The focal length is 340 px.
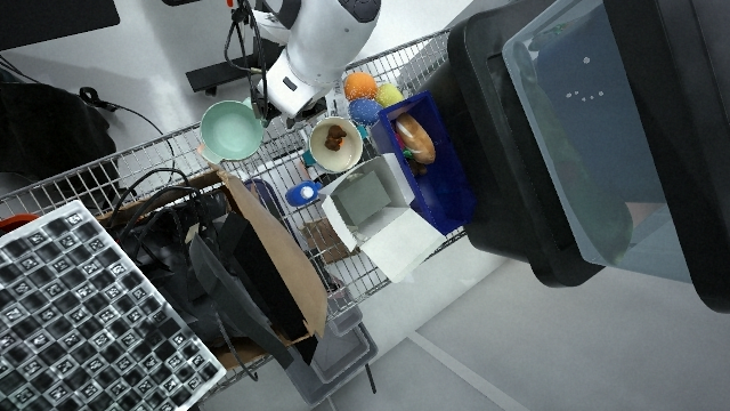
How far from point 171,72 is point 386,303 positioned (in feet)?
4.50

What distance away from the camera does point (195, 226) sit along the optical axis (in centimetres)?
51.9

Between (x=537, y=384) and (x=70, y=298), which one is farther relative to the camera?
(x=537, y=384)

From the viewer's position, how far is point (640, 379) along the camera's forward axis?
36.59 inches

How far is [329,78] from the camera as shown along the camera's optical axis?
18.69 inches

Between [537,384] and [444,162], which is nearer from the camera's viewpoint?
[444,162]

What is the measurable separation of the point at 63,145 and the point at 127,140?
0.31 m

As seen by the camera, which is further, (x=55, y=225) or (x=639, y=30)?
(x=55, y=225)

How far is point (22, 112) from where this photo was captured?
0.93 m

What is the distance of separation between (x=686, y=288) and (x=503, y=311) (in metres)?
0.62

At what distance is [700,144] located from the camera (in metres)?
0.35

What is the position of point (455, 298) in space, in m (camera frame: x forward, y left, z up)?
(1.777, -0.478, -0.490)

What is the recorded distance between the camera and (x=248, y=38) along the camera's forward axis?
1.46 meters

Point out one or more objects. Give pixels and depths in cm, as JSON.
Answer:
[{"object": "mint green pot", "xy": [233, 127], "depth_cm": 71.2}, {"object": "white cardboard box", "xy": [373, 209], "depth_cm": 74.4}, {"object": "dark brown plush toy", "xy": [334, 139], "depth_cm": 78.7}]

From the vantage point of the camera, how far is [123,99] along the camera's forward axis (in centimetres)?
130.1

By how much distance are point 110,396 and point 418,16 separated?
1891mm

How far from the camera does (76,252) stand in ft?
1.34

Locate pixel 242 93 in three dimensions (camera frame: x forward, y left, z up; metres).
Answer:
(1.446, 0.526, 0.482)
